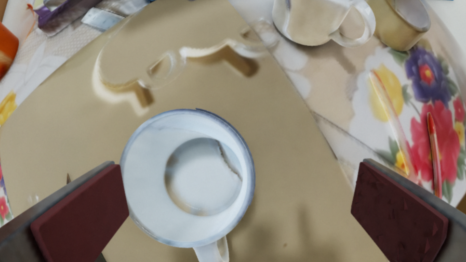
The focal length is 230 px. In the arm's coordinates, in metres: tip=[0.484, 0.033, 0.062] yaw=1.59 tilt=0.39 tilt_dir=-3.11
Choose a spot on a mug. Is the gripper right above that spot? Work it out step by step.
Mug: pixel (191, 191)
Going straight down, the gripper lands at: (238, 181)
Error right in the image ≈ -0.044 m
Error up in the image ≈ -0.010 m
Image right, in the arm's axes = (cos(yaw), sin(yaw)) = (cos(1.59), sin(1.59)) = (-0.019, 1.000)
Image up, in the arm's axes = (-sin(yaw), cos(yaw)) = (-1.000, -0.019)
Move = error right * image right + error up * image up = -0.044 * (-0.019, 1.000) + (-0.010) * (-1.000, -0.019) = (0.011, -0.044) m
Goal = tip + move = (0.484, 0.033) + (0.011, -0.044) = (0.495, -0.011) m
Distance to move = sqrt(0.011^2 + (-0.044)^2) = 0.045 m
Lined up (within 0.02 m)? 0.045 >= 0.02, so no
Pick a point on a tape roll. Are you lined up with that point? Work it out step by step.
Tape roll: pixel (390, 8)
Going straight down, the gripper lands at: (238, 181)
Error right in the image ≈ 0.189 m
Error up in the image ≈ 0.189 m
Image right, in the arm's axes = (cos(yaw), sin(yaw)) = (cos(1.59), sin(1.59)) = (-0.019, 1.000)
Image up, in the arm's axes = (-sin(yaw), cos(yaw)) = (-1.000, -0.019)
Move = error right * image right + error up * image up = 0.189 * (-0.019, 1.000) + 0.189 * (-1.000, -0.019) = (-0.193, 0.185) m
Goal = tip + move = (0.484, 0.033) + (-0.193, 0.185) = (0.291, 0.218) m
Distance to move = sqrt((-0.193)^2 + 0.185^2) = 0.267 m
Lined up (within 0.02 m)? 0.267 >= 0.02, so no
